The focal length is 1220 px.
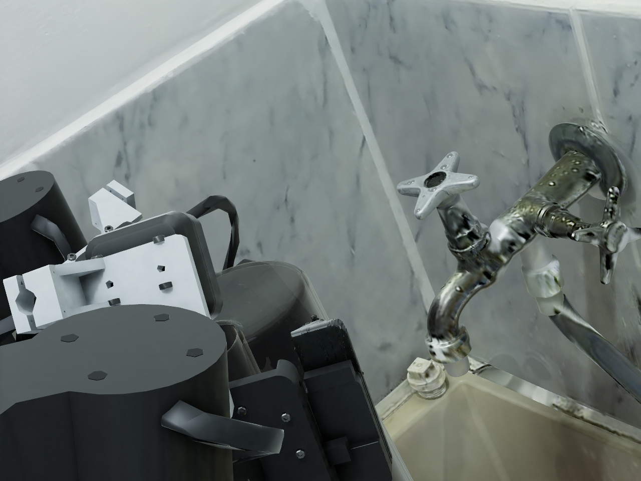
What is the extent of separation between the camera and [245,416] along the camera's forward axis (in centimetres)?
44.7

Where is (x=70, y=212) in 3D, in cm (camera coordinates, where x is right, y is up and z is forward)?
(-13.5, 1.5, 66.1)

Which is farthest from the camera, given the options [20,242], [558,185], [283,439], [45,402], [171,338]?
[558,185]

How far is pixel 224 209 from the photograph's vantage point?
639 mm

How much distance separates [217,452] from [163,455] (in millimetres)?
20

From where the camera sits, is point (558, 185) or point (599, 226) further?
point (558, 185)

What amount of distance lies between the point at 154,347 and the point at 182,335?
10mm

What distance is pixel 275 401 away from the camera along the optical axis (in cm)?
44.4

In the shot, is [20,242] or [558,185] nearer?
[20,242]

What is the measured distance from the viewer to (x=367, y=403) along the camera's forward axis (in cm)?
46.6

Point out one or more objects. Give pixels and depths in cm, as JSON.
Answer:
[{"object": "grey hose", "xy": [624, 376], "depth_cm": 76.4}, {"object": "metal valve handle", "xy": [612, 236], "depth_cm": 66.5}, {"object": "tap handle", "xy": [441, 188], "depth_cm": 67.2}, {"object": "small white plug", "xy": [431, 381], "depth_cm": 100.9}, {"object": "metal wall tap", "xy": [544, 201], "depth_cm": 71.0}]

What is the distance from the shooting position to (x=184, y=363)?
1.099 feet

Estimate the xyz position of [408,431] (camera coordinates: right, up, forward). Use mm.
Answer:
(72, -157, 1007)

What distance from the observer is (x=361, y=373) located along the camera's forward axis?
47.1cm

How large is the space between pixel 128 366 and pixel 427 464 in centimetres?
71.9

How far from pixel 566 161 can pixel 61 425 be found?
0.472m

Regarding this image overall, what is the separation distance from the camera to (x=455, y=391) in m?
1.025

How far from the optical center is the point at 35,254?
64.0 centimetres
